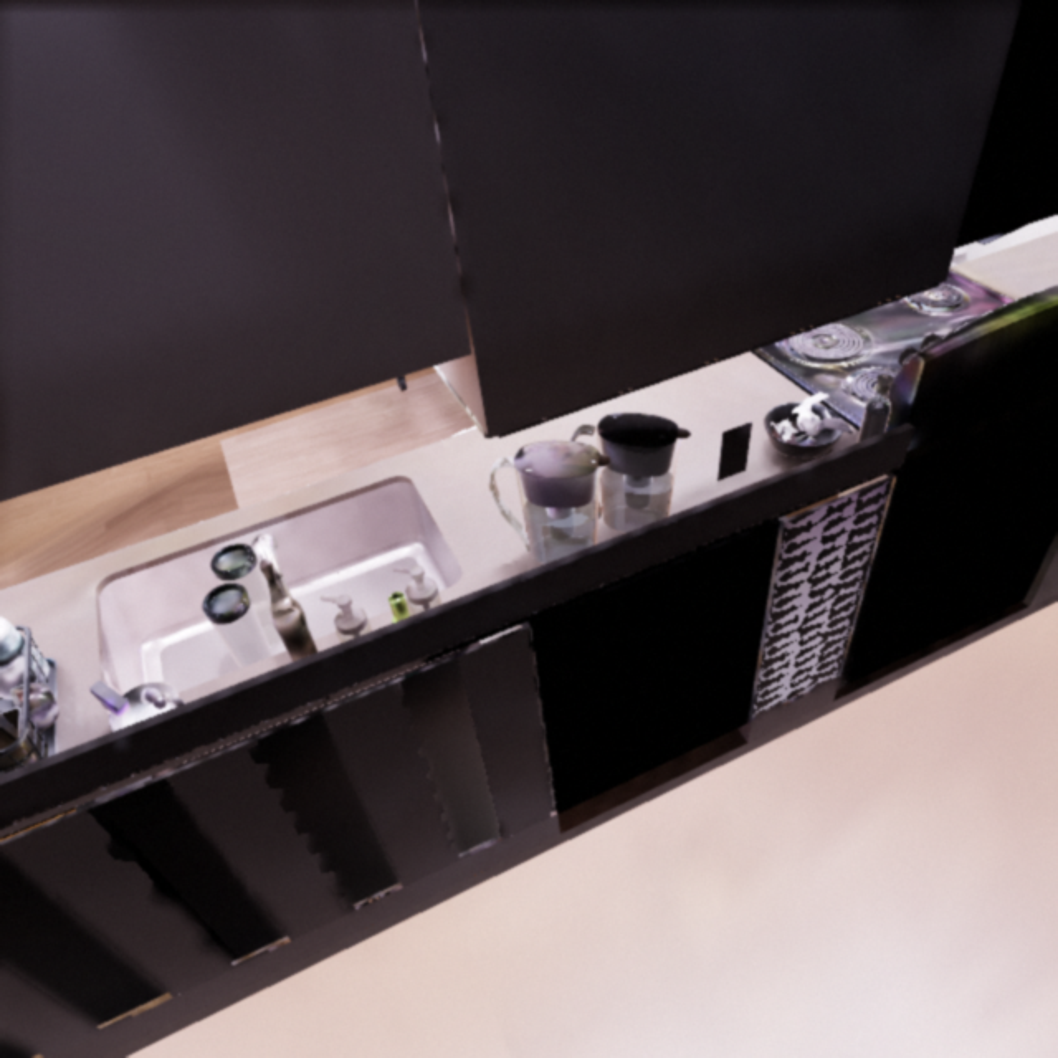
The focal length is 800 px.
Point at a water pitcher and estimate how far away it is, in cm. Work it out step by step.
Pixel: (544, 476)
Opposite edges: (489, 490), (598, 508)
Span in the image = √((598 − 489)² + (508 − 490)²) = 110 px
Real span ≈ 21.8 cm
Depth = focal length × real span ÷ span in the image = 800 × 21.8 ÷ 110 = 158.5 cm
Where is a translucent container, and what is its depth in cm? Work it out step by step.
Pixel: (255, 647)
Opposite edges: (216, 632), (257, 616)
Span in the image = √((257 − 216)² + (632 − 616)²) = 44 px
Real span ≈ 8.5 cm
Depth = focal length × real span ÷ span in the image = 800 × 8.5 ÷ 44 = 154.5 cm
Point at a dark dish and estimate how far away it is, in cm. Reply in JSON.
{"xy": [830, 440], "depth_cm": 186.8}
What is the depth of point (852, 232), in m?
1.329
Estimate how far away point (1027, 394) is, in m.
1.885
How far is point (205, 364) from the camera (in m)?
1.014
